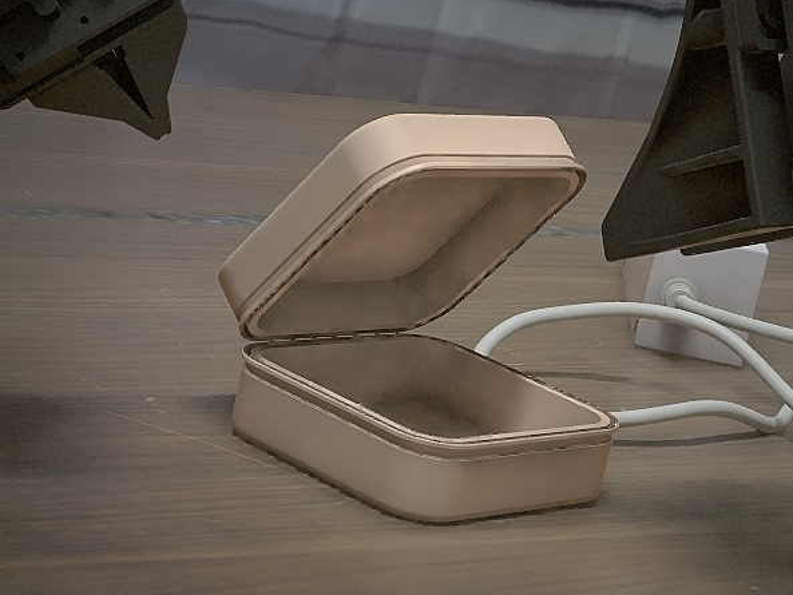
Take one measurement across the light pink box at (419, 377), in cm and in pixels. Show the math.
True size ≈ 12.5 cm
Edge pixels: (385, 116), (438, 521)
Size in the image = √((438 − 385)² + (521 − 116)²) = 408 px
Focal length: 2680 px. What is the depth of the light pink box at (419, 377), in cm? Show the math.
Distance from the camera = focal length × true size ÷ size in the image = 2680 × 12.5 ÷ 408 = 82.1 cm
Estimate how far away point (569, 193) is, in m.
0.892
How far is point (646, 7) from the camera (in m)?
1.634
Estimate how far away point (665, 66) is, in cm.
166.2
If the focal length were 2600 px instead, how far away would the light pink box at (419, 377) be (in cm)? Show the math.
Distance from the camera = focal length × true size ÷ size in the image = 2600 × 12.5 ÷ 408 = 79.7 cm
